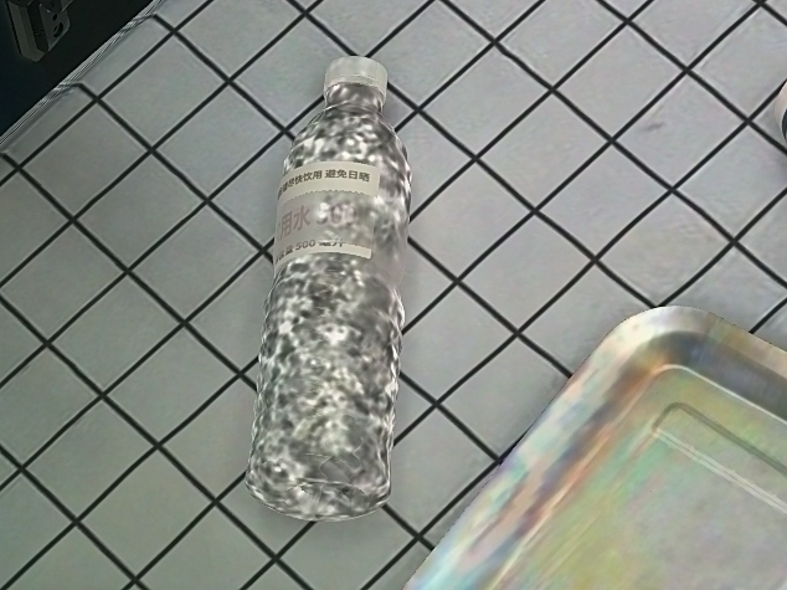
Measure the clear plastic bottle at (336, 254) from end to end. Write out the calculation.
Actual span ~ 19.8 cm
Edge pixels: (315, 521), (350, 82)
Span in pixels = sqrt((350 - 315)**2 + (521 - 82)**2) = 440 px
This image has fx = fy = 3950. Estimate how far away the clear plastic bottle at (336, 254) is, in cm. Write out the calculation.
Depth = focal length * actual span / span in pixels = 3950 * 19.8 / 440 = 177.8 cm
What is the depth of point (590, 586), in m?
1.623
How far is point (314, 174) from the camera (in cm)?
167.9
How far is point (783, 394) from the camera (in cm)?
165.1
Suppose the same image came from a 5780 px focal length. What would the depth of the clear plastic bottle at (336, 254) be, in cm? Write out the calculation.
Depth = focal length * actual span / span in pixels = 5780 * 19.8 / 440 = 260.1 cm
